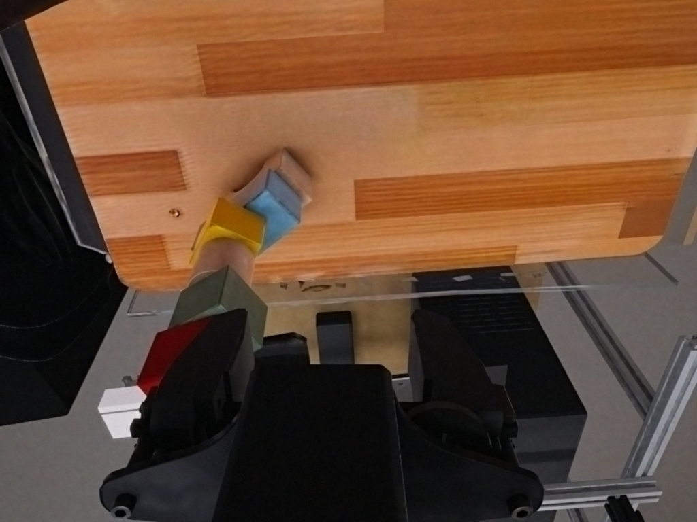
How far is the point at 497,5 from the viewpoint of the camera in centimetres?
29.1

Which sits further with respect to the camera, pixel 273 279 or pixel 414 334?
pixel 273 279

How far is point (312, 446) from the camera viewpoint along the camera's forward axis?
0.088 metres

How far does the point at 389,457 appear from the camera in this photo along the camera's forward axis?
0.282 feet

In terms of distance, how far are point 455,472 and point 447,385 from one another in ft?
0.083

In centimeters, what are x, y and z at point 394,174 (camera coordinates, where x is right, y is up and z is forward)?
(3.0, 5.7, 34.6)

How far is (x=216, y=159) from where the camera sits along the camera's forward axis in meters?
0.333

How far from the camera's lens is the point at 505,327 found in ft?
2.387

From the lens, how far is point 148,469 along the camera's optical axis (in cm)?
11.6

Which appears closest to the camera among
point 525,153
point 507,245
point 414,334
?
point 414,334

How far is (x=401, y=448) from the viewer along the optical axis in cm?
11.3

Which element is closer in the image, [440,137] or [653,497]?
[440,137]

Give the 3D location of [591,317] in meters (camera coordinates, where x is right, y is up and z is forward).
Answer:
(0.311, -0.073, 0.676)

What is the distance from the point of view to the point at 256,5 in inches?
11.20

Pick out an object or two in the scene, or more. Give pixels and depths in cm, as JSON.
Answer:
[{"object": "blue block", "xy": [285, 209], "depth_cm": 29.1}, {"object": "yellow cube", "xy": [218, 221], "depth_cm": 26.4}, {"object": "natural wood cylinder", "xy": [241, 262], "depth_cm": 25.4}]

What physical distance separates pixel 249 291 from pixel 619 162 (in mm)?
262

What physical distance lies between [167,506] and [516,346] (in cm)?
63.4

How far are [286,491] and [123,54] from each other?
0.287m
